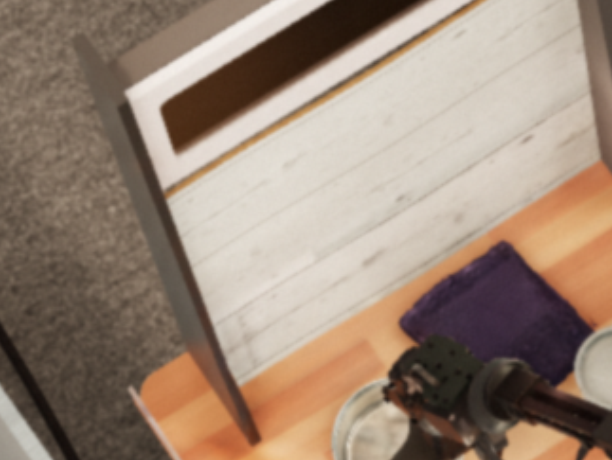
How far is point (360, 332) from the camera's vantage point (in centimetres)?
338.8

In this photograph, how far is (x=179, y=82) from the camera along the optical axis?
2.954 meters

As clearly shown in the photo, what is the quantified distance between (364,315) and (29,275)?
2.245 ft

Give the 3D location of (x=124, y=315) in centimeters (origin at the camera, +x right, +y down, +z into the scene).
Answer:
(-15.5, 7.3, 399.1)

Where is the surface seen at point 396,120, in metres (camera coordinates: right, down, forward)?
(0.061, -0.074, 3.170)

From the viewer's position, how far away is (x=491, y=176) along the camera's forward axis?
3335 millimetres

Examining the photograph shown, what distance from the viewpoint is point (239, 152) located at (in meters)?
3.081

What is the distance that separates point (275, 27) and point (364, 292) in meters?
0.443

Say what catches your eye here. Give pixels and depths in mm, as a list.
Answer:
- microwave door (279,42): 2995 mm

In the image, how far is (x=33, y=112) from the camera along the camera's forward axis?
4079mm

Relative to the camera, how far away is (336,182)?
3.197 meters

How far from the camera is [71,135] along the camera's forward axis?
160.08 inches

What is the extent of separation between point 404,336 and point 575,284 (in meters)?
0.128

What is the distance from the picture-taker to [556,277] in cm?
338.7
